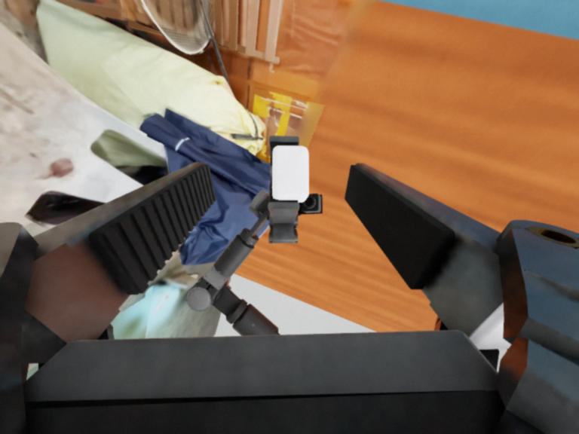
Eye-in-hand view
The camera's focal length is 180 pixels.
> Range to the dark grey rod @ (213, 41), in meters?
roughly 0.670 m
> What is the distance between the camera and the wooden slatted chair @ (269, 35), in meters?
roughly 0.674 m
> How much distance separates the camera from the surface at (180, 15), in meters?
roughly 0.594 m
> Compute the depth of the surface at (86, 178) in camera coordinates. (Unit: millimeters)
roughly 422 mm
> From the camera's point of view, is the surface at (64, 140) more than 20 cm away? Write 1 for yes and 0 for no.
1
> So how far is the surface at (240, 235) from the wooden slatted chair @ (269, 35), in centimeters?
roughly 78.0 cm
